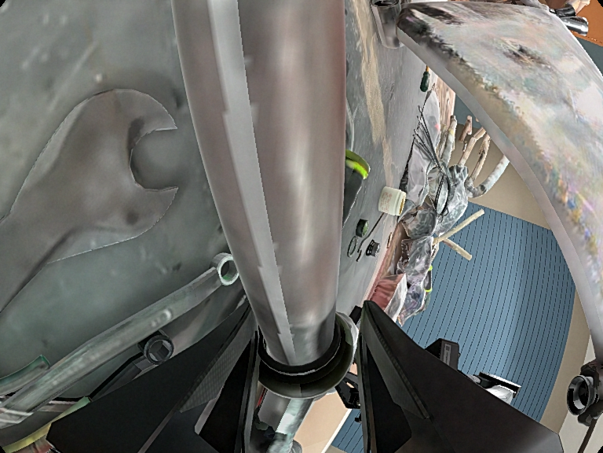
Behind the flat spanner located at (93, 174), at a greater camera distance, sits the long ring spanner located at (212, 278), by 7.0cm.
From where the picture was taken, the point at (297, 329) is about 6.2cm away.
The distance between the lens and the point at (314, 178) is 3.6cm.
The distance separating the long ring spanner located at (212, 278) and the point at (297, 329) is roughly 10.1cm.
The vector from the flat spanner located at (93, 174) to the point at (185, 48) has a length of 8.8cm.
The point at (454, 7) and the point at (185, 48) differ in depth, and the closer of them is the point at (185, 48).
The camera sees the point at (314, 452) at a depth of 75.6cm.
